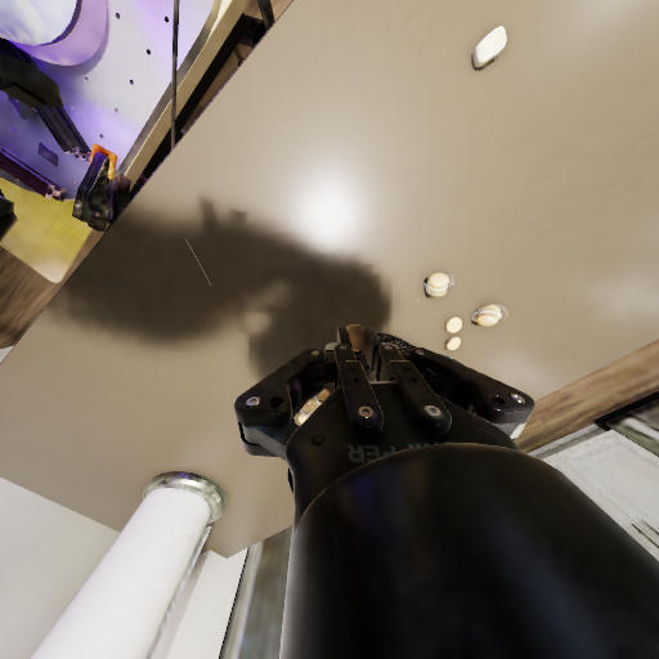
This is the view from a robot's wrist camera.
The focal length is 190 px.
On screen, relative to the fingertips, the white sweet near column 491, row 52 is higher.
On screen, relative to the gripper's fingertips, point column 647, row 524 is lower.
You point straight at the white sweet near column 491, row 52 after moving 15 cm to the right and 26 cm up.
